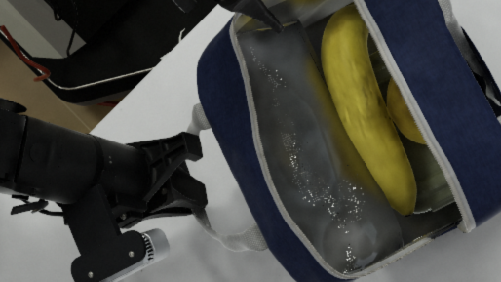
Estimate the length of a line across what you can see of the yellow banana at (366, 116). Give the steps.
Actual span ≈ 17.8 cm
Opposite edges: (334, 13), (395, 209)
Apparent span = √((395 − 334)² + (209 − 13)²) = 205 px
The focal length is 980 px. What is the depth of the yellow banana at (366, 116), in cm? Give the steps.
Distance = focal length × actual span ÷ apparent span = 980 × 17.8 ÷ 205 = 85.1 cm
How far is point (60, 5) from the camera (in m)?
1.467
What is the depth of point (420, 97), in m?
0.708
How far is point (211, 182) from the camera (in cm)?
92.6
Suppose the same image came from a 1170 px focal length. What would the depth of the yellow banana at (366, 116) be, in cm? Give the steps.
Distance = focal length × actual span ÷ apparent span = 1170 × 17.8 ÷ 205 = 101.6 cm
